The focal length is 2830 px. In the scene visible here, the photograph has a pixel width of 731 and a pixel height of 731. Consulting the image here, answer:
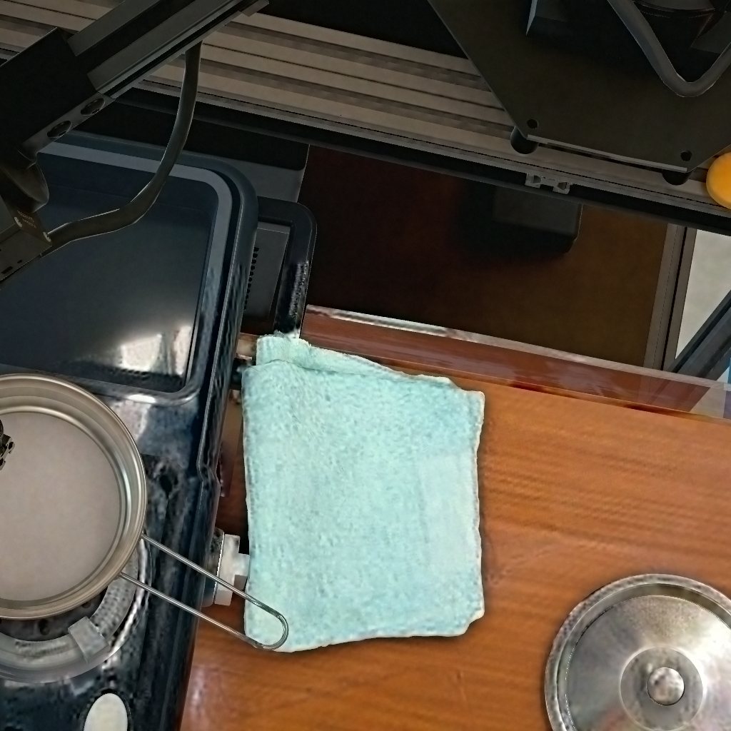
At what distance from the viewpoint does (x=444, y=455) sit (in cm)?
119.8

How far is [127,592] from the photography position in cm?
113.0

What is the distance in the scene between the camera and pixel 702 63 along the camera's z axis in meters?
1.229

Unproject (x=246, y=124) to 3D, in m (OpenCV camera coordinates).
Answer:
(-0.054, -0.109, 1.282)

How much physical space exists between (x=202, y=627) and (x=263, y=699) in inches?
1.54

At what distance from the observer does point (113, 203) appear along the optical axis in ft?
3.970

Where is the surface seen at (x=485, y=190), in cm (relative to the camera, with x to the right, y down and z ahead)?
(7.5, -10.9, 177.0)

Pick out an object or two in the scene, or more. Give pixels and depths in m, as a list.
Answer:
- light blue folded towel [389, 535]: 1.184 m
- silver pot [67, 547]: 1.127 m

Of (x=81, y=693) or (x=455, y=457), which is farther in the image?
(x=455, y=457)

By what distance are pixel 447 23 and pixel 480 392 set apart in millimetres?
163

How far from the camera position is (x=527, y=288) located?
1.776m

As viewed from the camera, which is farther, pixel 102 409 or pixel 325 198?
pixel 325 198

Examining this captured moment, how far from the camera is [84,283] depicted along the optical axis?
120.0 centimetres

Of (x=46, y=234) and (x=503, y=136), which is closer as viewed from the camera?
(x=46, y=234)

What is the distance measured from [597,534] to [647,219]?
61.9 cm

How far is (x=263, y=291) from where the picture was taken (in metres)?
1.683

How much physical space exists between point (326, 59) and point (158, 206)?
0.105 meters

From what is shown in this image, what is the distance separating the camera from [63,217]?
120.7cm
